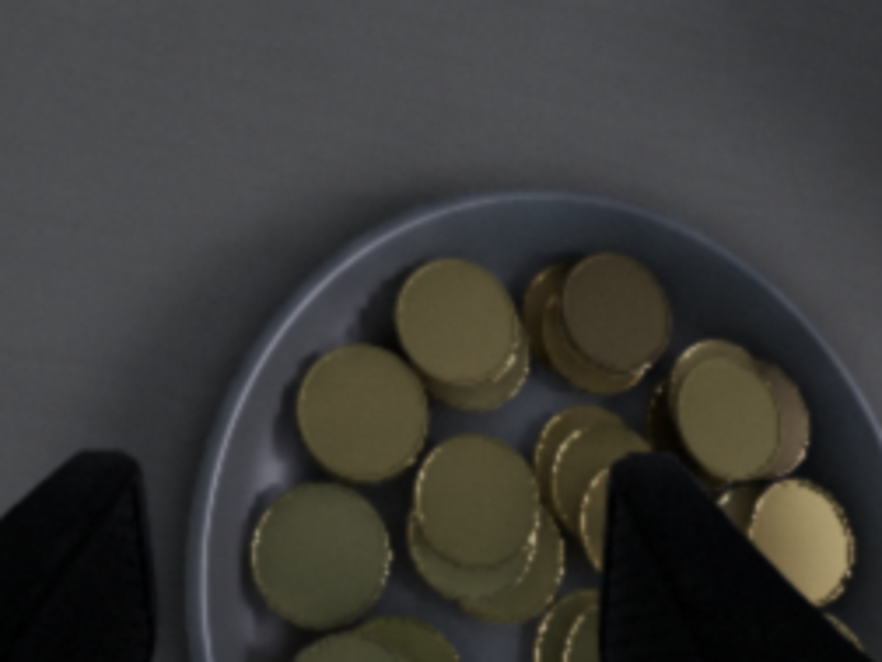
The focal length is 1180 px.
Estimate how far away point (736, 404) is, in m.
0.322
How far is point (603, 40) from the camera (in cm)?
36.5
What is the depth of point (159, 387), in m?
0.283
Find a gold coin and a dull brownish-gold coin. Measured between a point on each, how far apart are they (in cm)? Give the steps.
Gold coin: at (453, 309), depth ≈ 30.5 cm
Dull brownish-gold coin: at (596, 306), depth ≈ 32.1 cm
Gap across the image ≈ 3.9 cm
Depth gap = 32.1 - 30.5 = 1.6 cm
Total distance = √(gap across the image² + depth gap²) = √(3.9² + 1.6²) = 4.2 cm
